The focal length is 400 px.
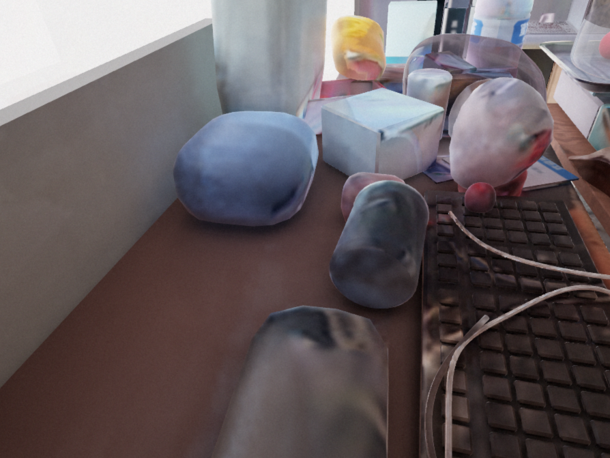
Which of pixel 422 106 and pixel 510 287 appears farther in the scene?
pixel 422 106

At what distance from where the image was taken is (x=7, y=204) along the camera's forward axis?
0.294m

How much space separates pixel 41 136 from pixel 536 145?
1.420 ft

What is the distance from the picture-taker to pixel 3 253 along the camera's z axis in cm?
29.4

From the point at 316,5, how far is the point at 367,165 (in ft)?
0.808

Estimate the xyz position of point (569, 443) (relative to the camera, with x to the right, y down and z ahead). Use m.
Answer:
(0.150, 0.122, 0.221)

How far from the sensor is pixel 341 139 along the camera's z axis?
498 millimetres

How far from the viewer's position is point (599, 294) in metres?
0.309

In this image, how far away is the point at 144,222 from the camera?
18.14 inches

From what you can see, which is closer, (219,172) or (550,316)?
(550,316)

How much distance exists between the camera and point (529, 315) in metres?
0.296

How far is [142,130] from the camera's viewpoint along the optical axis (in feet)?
1.461

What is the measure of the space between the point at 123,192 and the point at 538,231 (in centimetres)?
41.5

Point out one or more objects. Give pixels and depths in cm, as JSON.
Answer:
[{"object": "blue rounded block", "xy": [211, 175], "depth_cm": 39.7}, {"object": "pale box", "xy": [359, 122], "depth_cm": 45.9}]

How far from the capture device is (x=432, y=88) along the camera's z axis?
0.529 meters

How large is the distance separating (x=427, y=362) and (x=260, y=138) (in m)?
0.269

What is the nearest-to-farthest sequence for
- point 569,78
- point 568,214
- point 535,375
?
point 535,375, point 568,214, point 569,78

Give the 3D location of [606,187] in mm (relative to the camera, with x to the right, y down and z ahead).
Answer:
(467, -64, 614)
